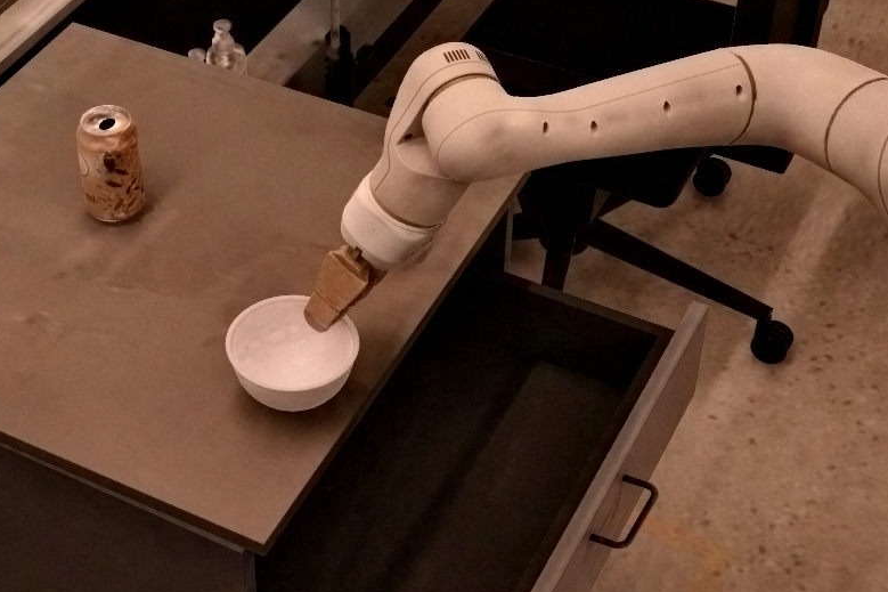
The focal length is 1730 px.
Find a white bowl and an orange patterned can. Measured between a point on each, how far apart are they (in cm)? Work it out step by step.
White bowl: pixel (308, 356), depth: about 169.4 cm
Orange patterned can: pixel (114, 127), depth: about 181.9 cm
Gap in the image plane: about 30.5 cm
Depth gap = 181.9 - 169.4 = 12.5 cm
Straight-line distance = sqrt(gap in the image plane^2 + depth gap^2) = sqrt(30.5^2 + 12.5^2) = 33.0 cm
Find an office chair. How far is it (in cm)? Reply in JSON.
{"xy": [575, 8], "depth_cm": 282.3}
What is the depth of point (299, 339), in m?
1.698
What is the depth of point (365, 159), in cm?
194.9
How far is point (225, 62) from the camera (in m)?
2.670
